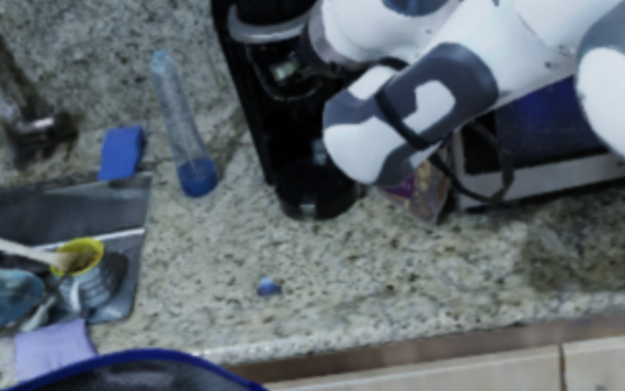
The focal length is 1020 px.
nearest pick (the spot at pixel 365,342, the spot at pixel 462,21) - The spot at pixel 462,21
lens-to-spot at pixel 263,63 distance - 4.4 ft
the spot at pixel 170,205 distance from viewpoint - 5.1 ft
